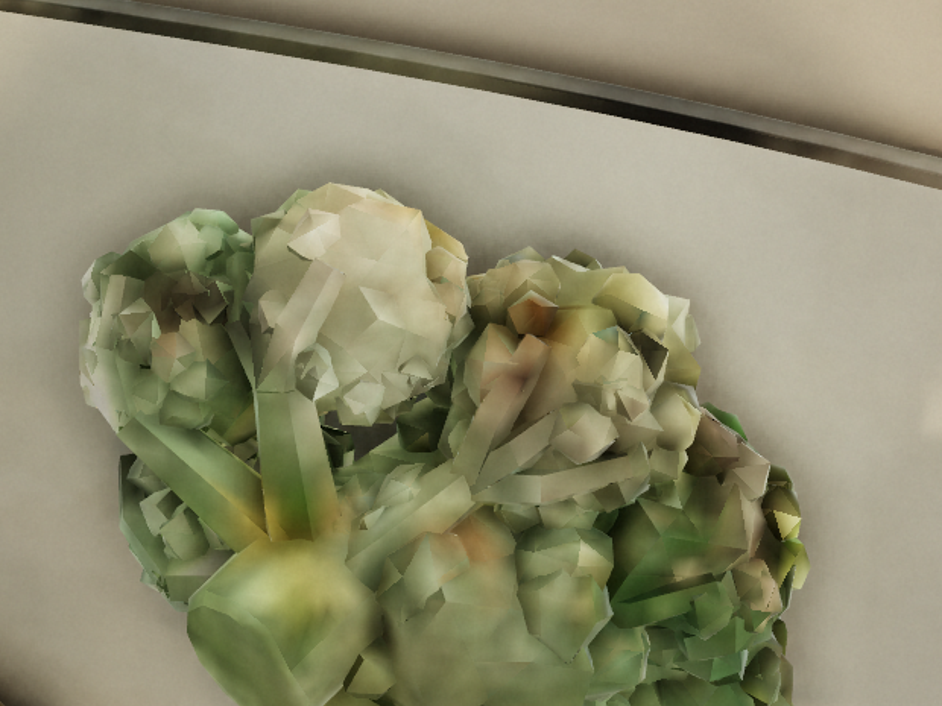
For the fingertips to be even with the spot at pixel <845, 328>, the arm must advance 29 millimetres.
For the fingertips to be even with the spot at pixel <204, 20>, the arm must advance 45 millimetres.
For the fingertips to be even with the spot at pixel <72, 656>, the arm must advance 32 millimetres.
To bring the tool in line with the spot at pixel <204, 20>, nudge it left.
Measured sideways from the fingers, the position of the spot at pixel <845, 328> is 31 millimetres right.
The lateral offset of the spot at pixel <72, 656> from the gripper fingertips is 48 millimetres left.
